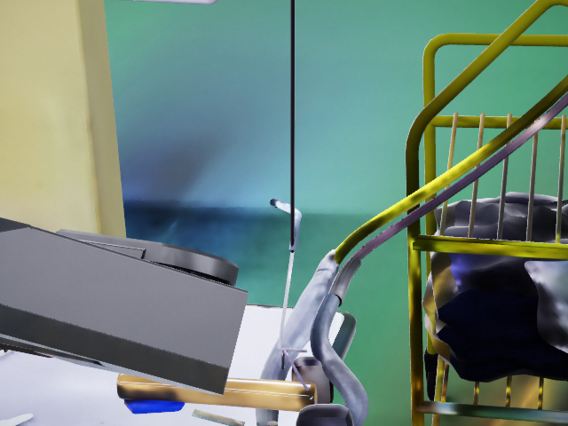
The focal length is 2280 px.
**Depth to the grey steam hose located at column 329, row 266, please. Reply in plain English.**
The depth is 2.27m.

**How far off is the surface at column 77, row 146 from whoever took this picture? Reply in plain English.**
That's 2.60m.

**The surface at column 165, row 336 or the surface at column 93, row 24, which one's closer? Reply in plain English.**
The surface at column 165, row 336 is closer.

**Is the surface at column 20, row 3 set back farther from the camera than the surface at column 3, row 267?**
yes

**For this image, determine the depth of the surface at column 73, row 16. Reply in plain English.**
Close to 2.54m.

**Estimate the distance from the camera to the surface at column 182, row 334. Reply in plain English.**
The camera is 1.79m from the surface at column 182, row 334.

